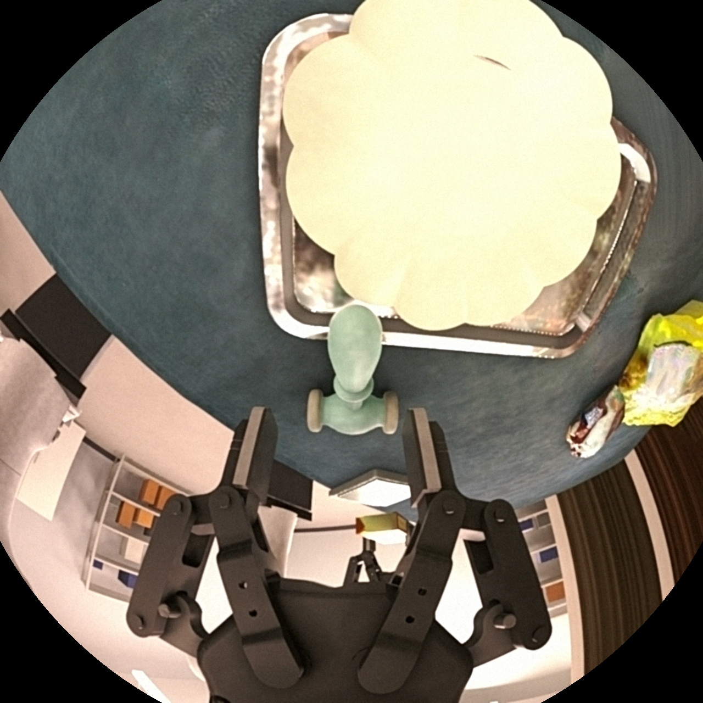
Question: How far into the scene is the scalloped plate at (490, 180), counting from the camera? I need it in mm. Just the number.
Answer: 107

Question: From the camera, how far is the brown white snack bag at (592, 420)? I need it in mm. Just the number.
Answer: 248

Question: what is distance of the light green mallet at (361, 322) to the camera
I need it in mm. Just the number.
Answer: 131

